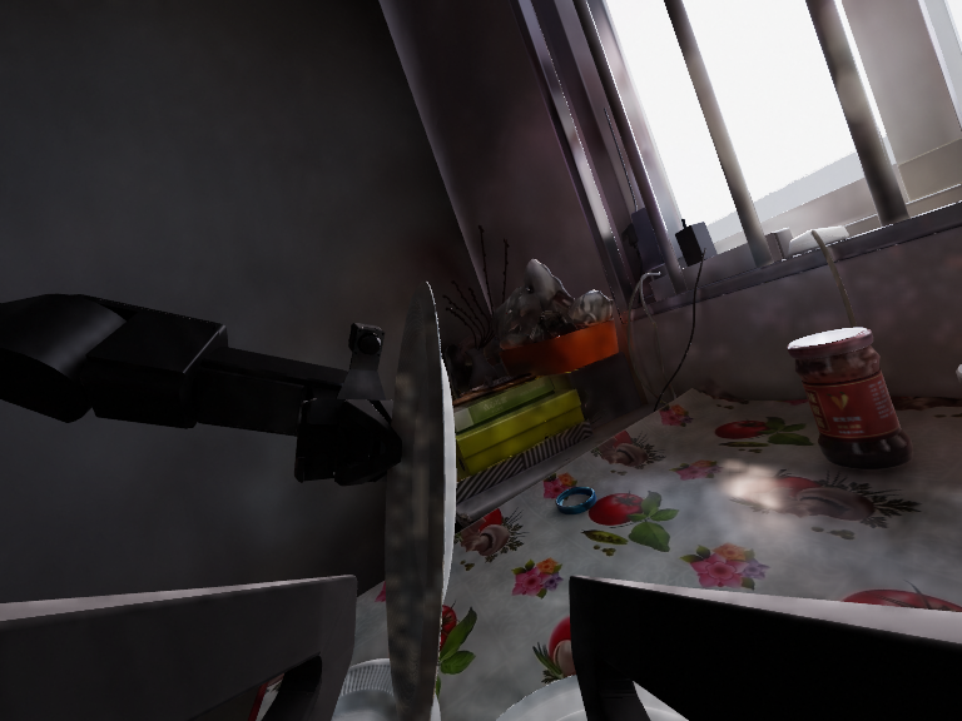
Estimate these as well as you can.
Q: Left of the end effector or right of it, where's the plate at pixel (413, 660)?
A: left
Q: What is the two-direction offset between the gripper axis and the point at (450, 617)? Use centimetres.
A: 3 centimeters to the left / 17 centimeters down
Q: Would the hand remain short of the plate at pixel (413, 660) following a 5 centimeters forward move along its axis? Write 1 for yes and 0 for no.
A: 1
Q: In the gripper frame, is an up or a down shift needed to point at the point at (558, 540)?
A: down
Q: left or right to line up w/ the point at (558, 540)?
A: right
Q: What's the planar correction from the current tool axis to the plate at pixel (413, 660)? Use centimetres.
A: 2 centimeters to the left / 5 centimeters down
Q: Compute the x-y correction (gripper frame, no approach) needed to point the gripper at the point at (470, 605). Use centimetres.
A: 1 centimeter to the left / 16 centimeters down
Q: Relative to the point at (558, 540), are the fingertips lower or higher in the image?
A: lower
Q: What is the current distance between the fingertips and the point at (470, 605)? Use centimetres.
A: ~36 centimeters
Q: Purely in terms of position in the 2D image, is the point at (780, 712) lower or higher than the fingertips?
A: lower
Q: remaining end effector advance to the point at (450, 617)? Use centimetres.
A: ~31 centimeters
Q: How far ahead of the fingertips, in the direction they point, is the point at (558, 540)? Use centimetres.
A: ~37 centimeters
